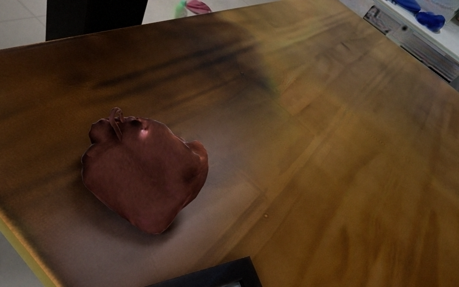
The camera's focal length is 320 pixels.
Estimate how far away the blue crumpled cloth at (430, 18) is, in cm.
113.1
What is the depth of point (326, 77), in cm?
59.8
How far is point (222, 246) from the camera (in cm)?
28.5
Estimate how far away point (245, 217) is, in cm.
31.7
